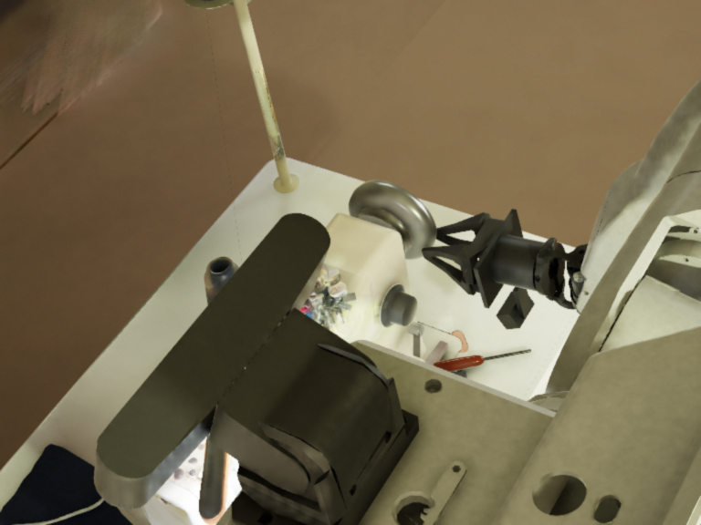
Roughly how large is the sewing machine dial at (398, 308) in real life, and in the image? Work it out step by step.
Real size ≈ 4.7 cm
Edges: (389, 327), (406, 293)
Apparent size = √((406 − 389)² + (327 − 293)²) = 38 px
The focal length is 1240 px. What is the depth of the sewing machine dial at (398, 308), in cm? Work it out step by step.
Distance from the camera = focal length × real size / apparent size = 1240 × 4.7 / 38 = 153.4 cm
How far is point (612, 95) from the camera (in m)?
3.051
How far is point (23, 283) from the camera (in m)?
2.912
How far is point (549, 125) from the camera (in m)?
3.012
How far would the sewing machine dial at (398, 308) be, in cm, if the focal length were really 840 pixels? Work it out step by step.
Distance from the camera = focal length × real size / apparent size = 840 × 4.7 / 38 = 103.9 cm
